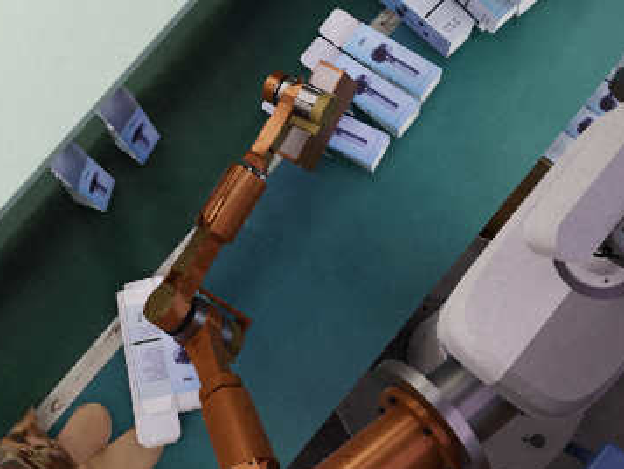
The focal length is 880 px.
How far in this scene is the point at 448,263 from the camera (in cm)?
148.1

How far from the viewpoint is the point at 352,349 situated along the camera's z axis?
1.449 metres

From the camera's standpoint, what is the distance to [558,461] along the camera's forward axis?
83.83 inches

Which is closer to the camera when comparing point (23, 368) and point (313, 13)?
point (23, 368)

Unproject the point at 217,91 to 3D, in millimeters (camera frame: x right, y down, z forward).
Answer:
(-168, -253, 1571)

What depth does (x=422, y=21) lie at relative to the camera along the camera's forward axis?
1530mm

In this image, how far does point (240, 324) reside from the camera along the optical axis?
1243 millimetres

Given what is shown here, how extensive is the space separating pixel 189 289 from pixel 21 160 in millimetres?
285

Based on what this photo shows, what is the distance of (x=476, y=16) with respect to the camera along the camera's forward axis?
1509 mm

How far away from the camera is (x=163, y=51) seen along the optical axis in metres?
1.591

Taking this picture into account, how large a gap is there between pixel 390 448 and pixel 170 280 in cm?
43.0

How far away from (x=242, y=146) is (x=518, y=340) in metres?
0.815

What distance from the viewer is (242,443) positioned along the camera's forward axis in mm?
1000

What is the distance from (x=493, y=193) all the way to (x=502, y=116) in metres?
0.138

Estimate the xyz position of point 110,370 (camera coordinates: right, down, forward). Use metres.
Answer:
(-0.334, 0.225, 1.446)

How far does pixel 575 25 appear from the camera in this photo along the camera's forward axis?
62.08 inches

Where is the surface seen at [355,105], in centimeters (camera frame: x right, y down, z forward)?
(7.5, -22.3, 154.8)

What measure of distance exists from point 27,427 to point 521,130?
955 millimetres

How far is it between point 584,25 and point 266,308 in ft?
2.426
